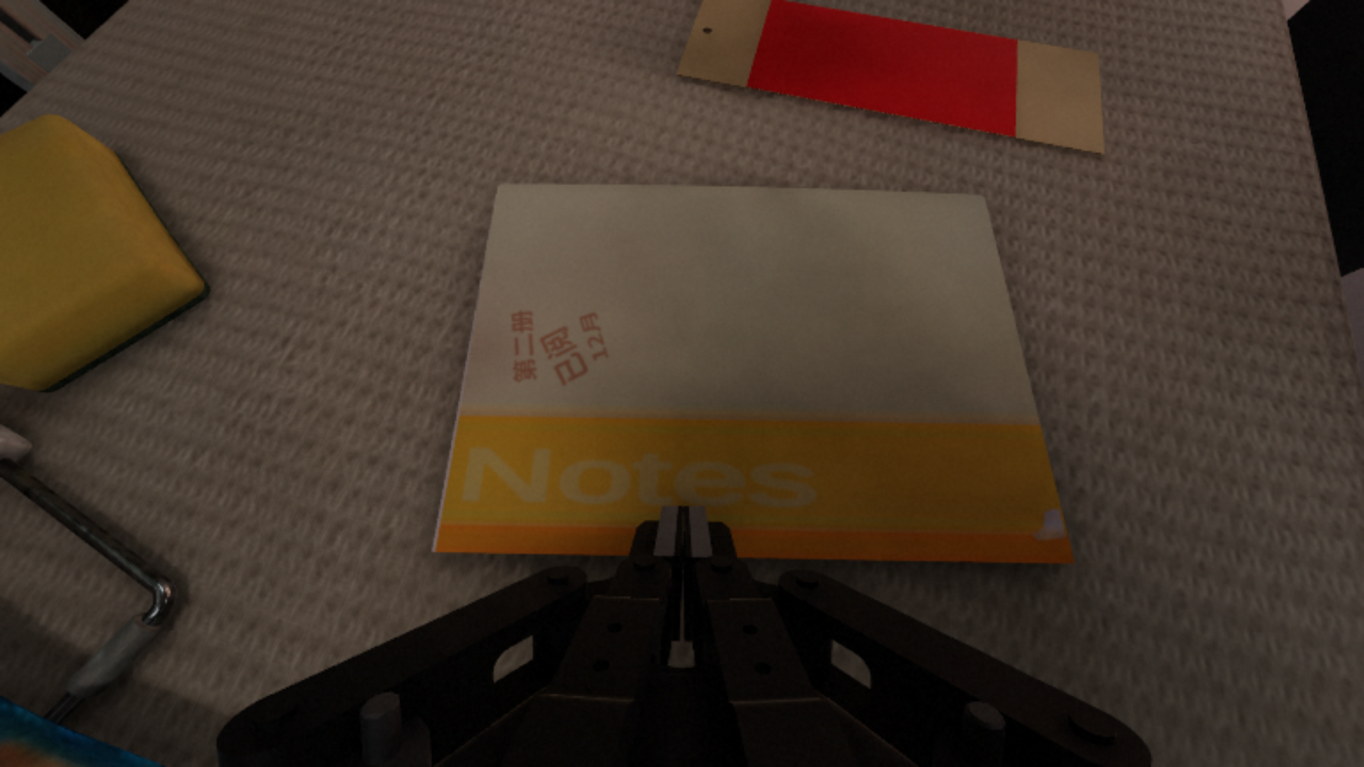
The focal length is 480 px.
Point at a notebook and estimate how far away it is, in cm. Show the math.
Location: (581, 357)
Endpoints: (465, 367), (1027, 377)
Span in pixels = √((1027 − 465)² + (377 − 367)²) = 562 px
True span ≈ 21.1 cm
Depth = focal length × true span / span in pixels = 480 × 21.1 / 562 = 18.0 cm
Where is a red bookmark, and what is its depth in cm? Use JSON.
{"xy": [796, 34], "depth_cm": 25.3}
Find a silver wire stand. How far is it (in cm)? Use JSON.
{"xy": [166, 600], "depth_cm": 15.6}
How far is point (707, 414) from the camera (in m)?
0.176
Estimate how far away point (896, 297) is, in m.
0.192
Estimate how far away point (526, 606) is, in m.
0.094
